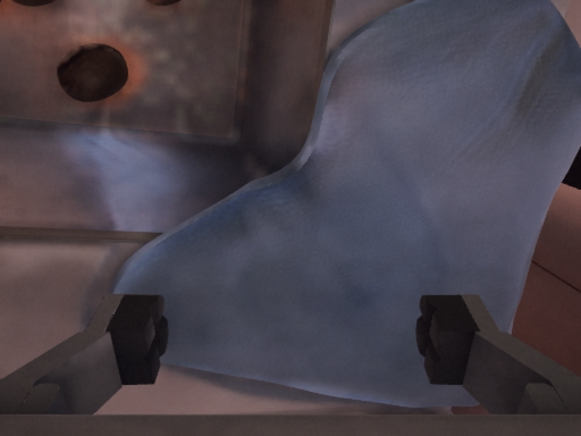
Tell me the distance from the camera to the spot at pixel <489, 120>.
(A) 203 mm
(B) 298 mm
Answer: (A) 203 mm
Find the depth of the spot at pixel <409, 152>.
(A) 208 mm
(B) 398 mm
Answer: (A) 208 mm
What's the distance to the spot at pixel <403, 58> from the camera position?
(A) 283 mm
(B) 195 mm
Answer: (B) 195 mm
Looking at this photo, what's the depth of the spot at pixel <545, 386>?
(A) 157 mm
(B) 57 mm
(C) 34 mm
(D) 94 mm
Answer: (D) 94 mm
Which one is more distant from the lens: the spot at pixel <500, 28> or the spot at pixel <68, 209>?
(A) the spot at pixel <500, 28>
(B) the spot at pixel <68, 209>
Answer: (B) the spot at pixel <68, 209>
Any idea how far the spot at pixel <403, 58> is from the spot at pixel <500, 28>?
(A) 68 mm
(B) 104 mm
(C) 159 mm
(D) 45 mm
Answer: (D) 45 mm
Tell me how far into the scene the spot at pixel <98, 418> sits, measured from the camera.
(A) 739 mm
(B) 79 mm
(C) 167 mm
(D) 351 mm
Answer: (B) 79 mm
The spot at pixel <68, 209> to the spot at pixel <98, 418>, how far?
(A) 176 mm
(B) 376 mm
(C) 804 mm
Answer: (A) 176 mm
